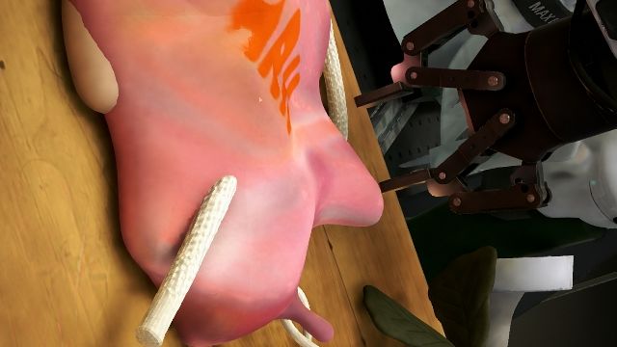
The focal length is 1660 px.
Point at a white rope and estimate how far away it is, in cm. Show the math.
Position in the image: (205, 218)
Endpoints: (177, 255), (199, 266)
Apparent size = √((199 − 177)² + (266 − 255)²) = 25 px
Real size ≈ 1.3 cm
Depth = focal length × real size ÷ apparent size = 1660 × 1.3 ÷ 25 = 86.3 cm
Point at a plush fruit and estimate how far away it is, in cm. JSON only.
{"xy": [468, 296], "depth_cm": 116.0}
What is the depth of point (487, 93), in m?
1.028
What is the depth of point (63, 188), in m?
0.844
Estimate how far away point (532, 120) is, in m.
1.016
